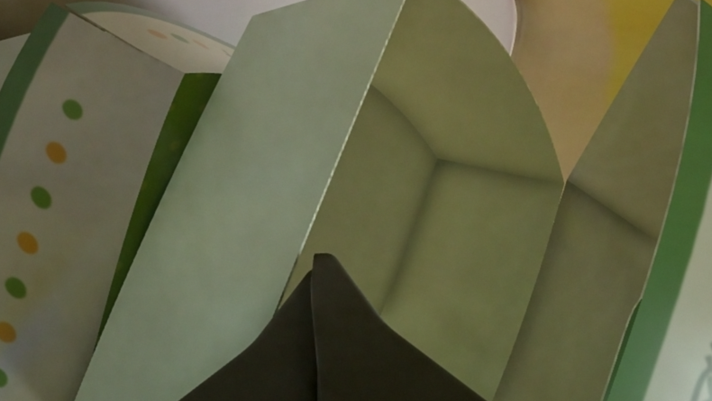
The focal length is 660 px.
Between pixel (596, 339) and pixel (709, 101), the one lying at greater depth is pixel (596, 339).
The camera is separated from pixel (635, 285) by 19.0 centimeters.
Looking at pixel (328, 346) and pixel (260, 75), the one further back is pixel (260, 75).
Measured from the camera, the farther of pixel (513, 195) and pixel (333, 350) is pixel (513, 195).
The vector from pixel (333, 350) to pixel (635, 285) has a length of 15.3 centimeters.
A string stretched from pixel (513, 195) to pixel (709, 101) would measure 11.5 centimeters.
